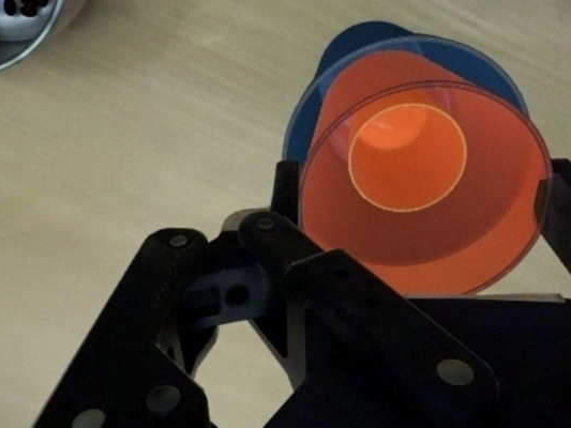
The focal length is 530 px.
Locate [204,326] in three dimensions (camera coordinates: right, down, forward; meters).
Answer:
(-0.018, 0.025, 0.120)

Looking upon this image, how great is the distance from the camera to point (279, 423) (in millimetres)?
75

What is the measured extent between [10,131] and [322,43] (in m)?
0.187

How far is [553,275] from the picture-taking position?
0.346 m

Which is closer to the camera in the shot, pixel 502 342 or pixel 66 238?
pixel 502 342

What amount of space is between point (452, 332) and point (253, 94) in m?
0.229

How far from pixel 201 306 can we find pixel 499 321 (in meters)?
0.061

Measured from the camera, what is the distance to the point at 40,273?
36.2cm

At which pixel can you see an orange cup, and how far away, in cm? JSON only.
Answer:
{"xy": [399, 143], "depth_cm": 23.1}

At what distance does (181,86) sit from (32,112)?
0.290ft

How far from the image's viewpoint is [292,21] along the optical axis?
0.278 metres

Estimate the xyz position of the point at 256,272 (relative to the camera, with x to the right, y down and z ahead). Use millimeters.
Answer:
(-6, 13, 118)

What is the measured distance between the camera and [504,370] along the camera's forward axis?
8.1 centimetres

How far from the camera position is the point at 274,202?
134mm

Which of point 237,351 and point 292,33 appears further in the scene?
point 237,351

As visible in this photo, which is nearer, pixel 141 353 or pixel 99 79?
pixel 141 353

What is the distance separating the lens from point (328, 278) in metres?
0.092

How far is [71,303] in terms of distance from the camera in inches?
14.70
